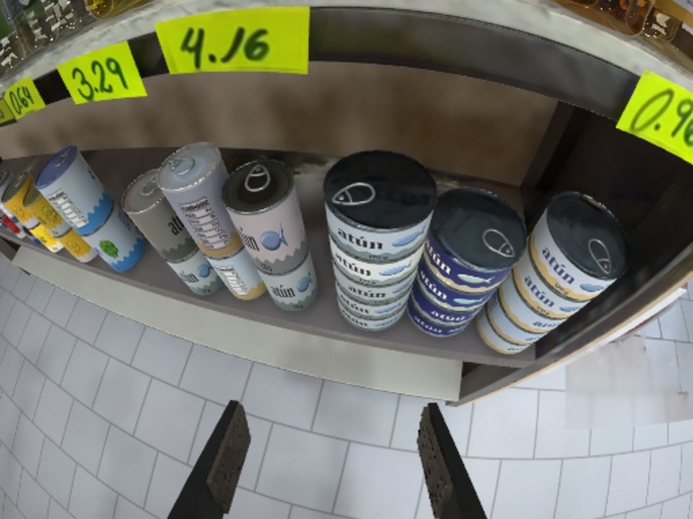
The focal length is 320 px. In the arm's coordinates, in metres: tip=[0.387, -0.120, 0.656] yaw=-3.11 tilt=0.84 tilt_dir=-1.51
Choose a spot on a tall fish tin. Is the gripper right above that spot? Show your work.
Tall fish tin: at (263, 204)
Where the gripper would land: (353, 436)
Error right in the image ~ -0.058 m
Error up in the image ~ 0.154 m
Image right, in the arm's axes = (cos(yaw), sin(yaw)) = (cos(-3.11), sin(-3.11)) = (-1.000, -0.032)
Image up, in the arm's axes = (-sin(yaw), cos(yaw)) = (0.032, -1.000)
Move = error right * image right + error up * image up = -0.058 * (-1.000, -0.032) + 0.154 * (0.032, -1.000) = (0.063, -0.152) m
Target = tip + move = (0.387, -0.120) + (0.063, -0.152) = (0.450, -0.272) m
Distance to move = sqrt(0.063**2 + (-0.152)**2) = 0.165 m
Lined up (within 0.02 m)? 0.165 >= 0.02, so no
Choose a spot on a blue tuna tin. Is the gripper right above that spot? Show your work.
Blue tuna tin: at (481, 219)
Where the gripper would land: (353, 436)
Error right in the image ~ 0.118 m
Error up in the image ~ 0.158 m
Image right, in the arm's axes = (cos(yaw), sin(yaw)) = (cos(-3.11), sin(-3.11)) = (-1.000, -0.032)
Image up, in the arm's axes = (-sin(yaw), cos(yaw)) = (0.032, -1.000)
Move = error right * image right + error up * image up = 0.118 * (-1.000, -0.032) + 0.158 * (0.032, -1.000) = (-0.113, -0.162) m
Target = tip + move = (0.387, -0.120) + (-0.113, -0.162) = (0.274, -0.282) m
Distance to move = sqrt((-0.113)**2 + (-0.162)**2) = 0.198 m
Lined up (within 0.02 m)? 0.198 >= 0.02, so no
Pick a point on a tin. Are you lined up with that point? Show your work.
Tin: at (205, 173)
Where the gripper would land: (353, 436)
Error right in the image ~ -0.107 m
Error up in the image ~ 0.177 m
Image right, in the arm's axes = (cos(yaw), sin(yaw)) = (cos(-3.11), sin(-3.11)) = (-1.000, -0.032)
Image up, in the arm's axes = (-sin(yaw), cos(yaw)) = (0.032, -1.000)
Move = error right * image right + error up * image up = -0.107 * (-1.000, -0.032) + 0.177 * (0.032, -1.000) = (0.113, -0.174) m
Target = tip + move = (0.387, -0.120) + (0.113, -0.174) = (0.500, -0.294) m
Distance to move = sqrt(0.113**2 + (-0.174)**2) = 0.207 m
Lined up (within 0.02 m)? 0.207 >= 0.02, so no
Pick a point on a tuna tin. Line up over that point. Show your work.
Tuna tin: at (374, 184)
Where the gripper would land: (353, 436)
Error right in the image ~ 0.025 m
Error up in the image ~ 0.164 m
Image right, in the arm's axes = (cos(yaw), sin(yaw)) = (cos(-3.11), sin(-3.11)) = (-1.000, -0.032)
Image up, in the arm's axes = (-sin(yaw), cos(yaw)) = (0.032, -1.000)
Move = error right * image right + error up * image up = 0.025 * (-1.000, -0.032) + 0.164 * (0.032, -1.000) = (-0.020, -0.165) m
Target = tip + move = (0.387, -0.120) + (-0.020, -0.165) = (0.367, -0.285) m
Distance to move = sqrt((-0.020)**2 + (-0.165)**2) = 0.166 m
Lined up to begin with (within 0.02 m)? 0.166 >= 0.02, so no
